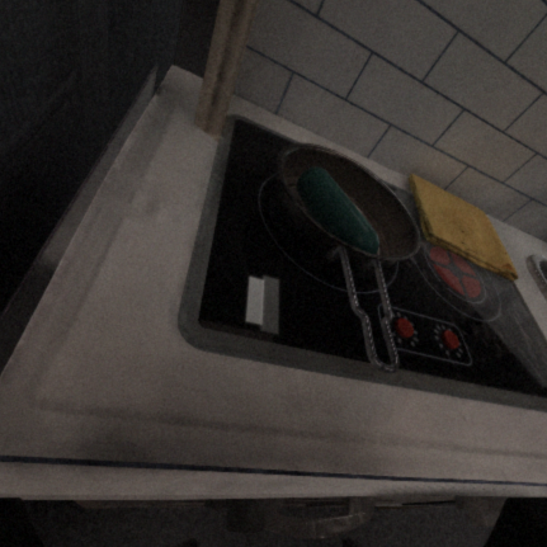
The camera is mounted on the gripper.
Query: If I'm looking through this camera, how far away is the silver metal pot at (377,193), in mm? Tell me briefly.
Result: 221 mm.
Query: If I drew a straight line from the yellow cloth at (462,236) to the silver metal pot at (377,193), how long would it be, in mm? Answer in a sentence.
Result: I get 107 mm.
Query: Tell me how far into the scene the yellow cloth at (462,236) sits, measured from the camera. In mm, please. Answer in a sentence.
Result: That's 269 mm.
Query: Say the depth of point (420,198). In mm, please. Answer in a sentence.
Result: It's roughly 280 mm from the lens.
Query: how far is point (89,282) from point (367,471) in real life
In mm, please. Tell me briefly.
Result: Roughly 137 mm in a straight line.
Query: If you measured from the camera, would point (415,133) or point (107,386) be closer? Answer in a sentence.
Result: That would be point (107,386).
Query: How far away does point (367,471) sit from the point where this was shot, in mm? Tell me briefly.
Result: About 124 mm.
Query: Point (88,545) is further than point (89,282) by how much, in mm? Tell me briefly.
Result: 392 mm.
